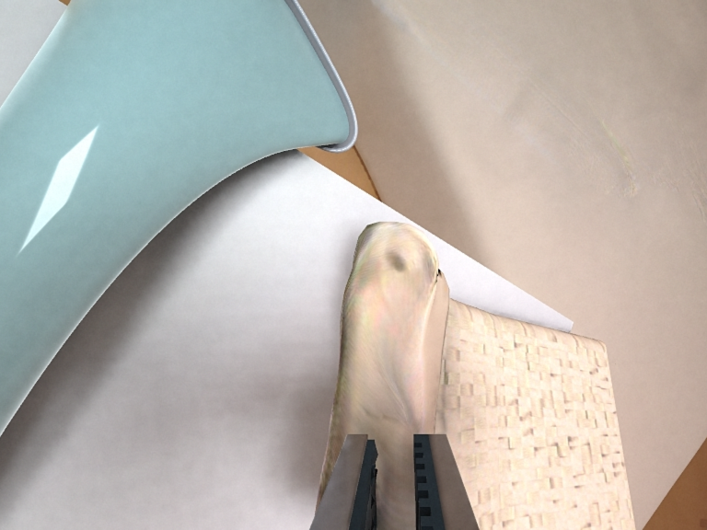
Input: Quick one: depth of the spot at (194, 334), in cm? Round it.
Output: 16 centimeters.
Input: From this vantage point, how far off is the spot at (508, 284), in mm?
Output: 201 millimeters.
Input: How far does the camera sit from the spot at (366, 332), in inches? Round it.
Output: 4 inches.
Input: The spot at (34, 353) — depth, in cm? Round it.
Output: 11 centimeters.
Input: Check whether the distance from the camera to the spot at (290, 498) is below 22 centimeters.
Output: Yes.
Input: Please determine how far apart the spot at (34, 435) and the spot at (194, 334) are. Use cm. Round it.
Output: 7 centimeters.
